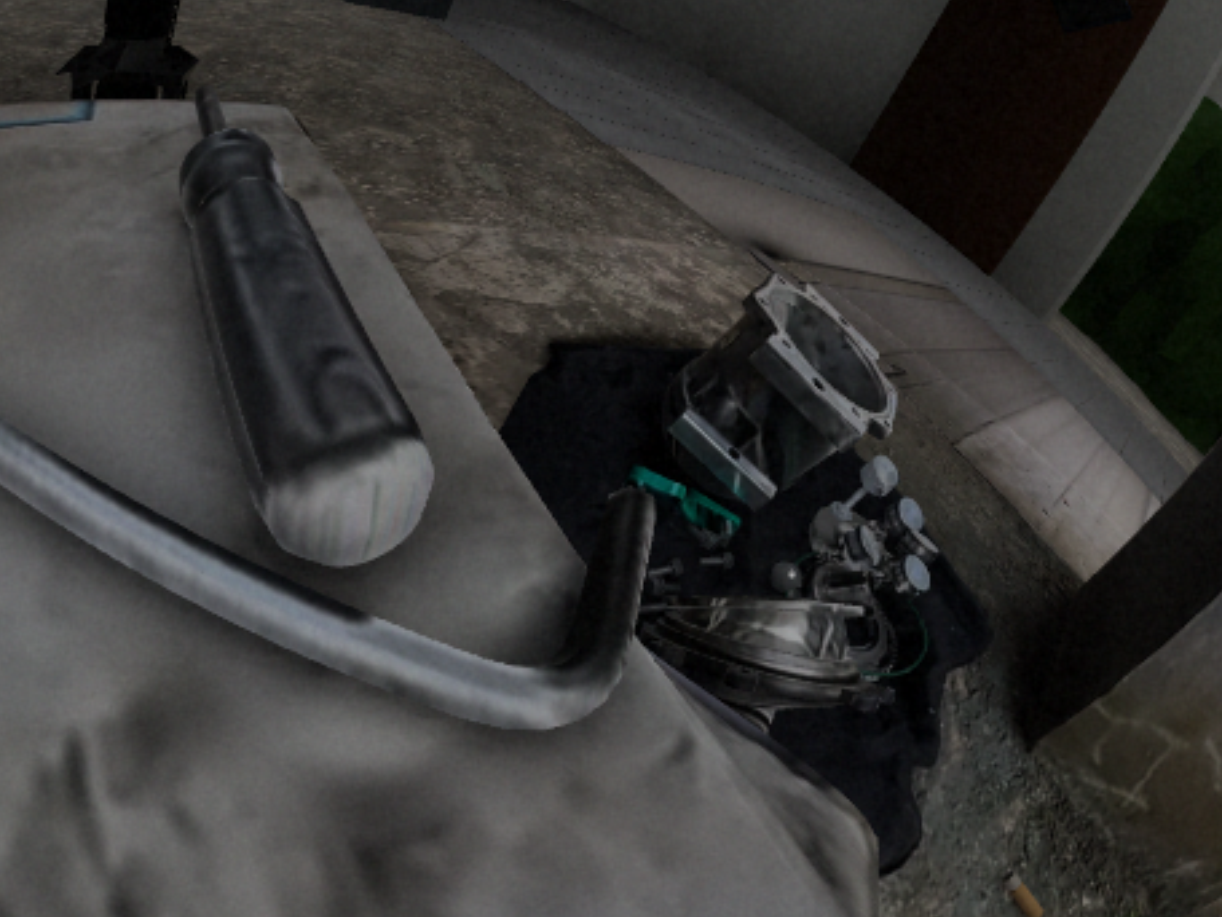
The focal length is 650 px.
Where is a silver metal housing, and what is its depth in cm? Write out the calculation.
Position in the image: (770, 433)
Edges: (713, 343), (825, 455)
Apparent span = √((825 - 713)² + (455 - 343)²) = 158 px
Real span ≈ 12.3 cm
Distance = focal length · real span / apparent span = 650 · 12.3 / 158 = 50.6 cm
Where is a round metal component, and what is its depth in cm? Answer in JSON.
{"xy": [877, 650], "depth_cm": 45.5}
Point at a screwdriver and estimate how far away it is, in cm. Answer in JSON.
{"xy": [322, 427], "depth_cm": 6.9}
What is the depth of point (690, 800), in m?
0.080
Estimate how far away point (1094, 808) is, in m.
0.412
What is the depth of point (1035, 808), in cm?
41.1
